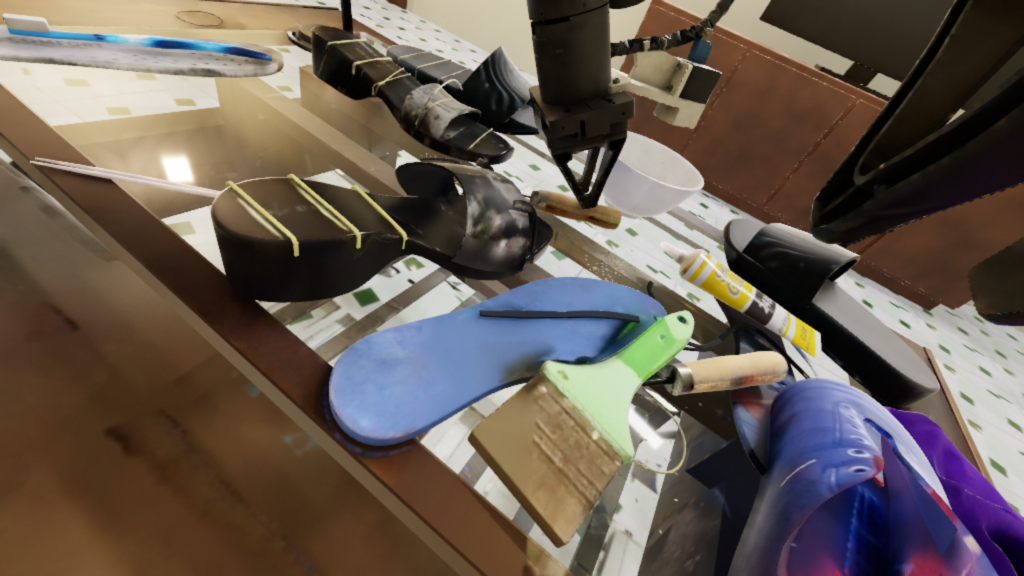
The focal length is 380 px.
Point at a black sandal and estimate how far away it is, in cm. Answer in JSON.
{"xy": [499, 234], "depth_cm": 25.3}
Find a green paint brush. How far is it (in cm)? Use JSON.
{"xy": [562, 452], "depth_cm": 18.8}
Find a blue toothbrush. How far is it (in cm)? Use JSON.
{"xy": [16, 26], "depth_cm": 28.7}
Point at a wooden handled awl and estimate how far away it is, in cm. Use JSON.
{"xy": [607, 213], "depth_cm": 37.8}
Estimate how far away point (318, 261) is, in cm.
20.4
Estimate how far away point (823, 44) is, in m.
1.604
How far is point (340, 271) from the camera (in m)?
0.219
